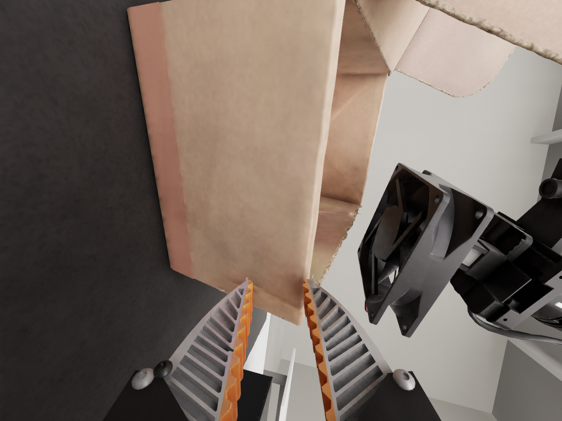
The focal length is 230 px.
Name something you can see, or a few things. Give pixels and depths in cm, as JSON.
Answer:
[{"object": "black cooling fan", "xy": [402, 230], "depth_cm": 15.2}]

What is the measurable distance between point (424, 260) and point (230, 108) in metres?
0.122

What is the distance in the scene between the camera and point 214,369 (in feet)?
0.201

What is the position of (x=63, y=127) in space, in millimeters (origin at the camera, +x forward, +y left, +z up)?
(76, 71, 27)

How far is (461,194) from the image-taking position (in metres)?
0.130

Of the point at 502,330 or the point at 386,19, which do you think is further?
the point at 502,330

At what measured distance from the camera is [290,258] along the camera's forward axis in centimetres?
9.5

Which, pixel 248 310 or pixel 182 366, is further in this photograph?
pixel 248 310

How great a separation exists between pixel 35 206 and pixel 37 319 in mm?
37

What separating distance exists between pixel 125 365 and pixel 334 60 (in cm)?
16.0

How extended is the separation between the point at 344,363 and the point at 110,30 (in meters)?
0.136

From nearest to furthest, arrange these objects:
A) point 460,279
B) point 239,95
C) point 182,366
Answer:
point 182,366 → point 239,95 → point 460,279

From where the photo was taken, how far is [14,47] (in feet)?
0.204

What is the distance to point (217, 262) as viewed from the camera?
0.118 m

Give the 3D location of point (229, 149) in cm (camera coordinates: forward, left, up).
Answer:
(9.0, 2.0, 2.3)

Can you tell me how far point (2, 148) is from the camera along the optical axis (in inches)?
2.47

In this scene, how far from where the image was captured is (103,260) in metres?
0.097

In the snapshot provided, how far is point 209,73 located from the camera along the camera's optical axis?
8.3 centimetres
